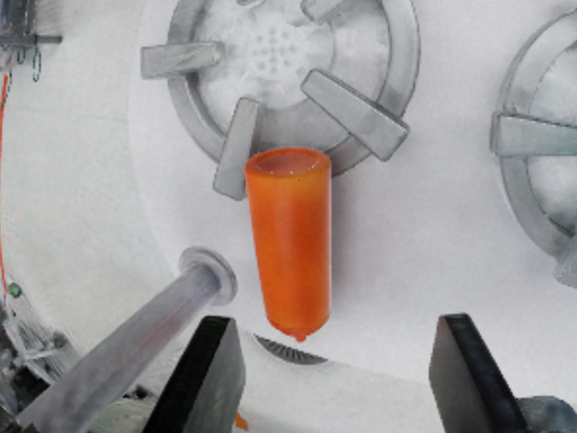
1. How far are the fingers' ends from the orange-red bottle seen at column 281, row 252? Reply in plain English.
Estimated at 6.6 cm.
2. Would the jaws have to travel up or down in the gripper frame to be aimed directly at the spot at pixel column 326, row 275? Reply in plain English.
In gripper coordinates, pointing straight at the spot at pixel column 326, row 275 requires the gripper to move down.
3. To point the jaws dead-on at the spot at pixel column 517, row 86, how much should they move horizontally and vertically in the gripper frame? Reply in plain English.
Move 7.8 cm right and 6.3 cm up to align with the spot at pixel column 517, row 86.
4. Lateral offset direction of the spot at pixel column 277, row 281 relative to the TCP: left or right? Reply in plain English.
For the spot at pixel column 277, row 281, it's left.
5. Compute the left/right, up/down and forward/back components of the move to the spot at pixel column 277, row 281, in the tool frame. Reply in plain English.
The fingertips will meet the spot at pixel column 277, row 281 after a gripper-frame move of 2.5 cm left, 2.3 cm down and 6.6 cm forward.
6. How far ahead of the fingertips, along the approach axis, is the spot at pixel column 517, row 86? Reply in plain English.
Estimated 7.3 cm.
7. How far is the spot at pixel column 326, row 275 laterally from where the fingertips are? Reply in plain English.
My estimate is 0.4 cm left.
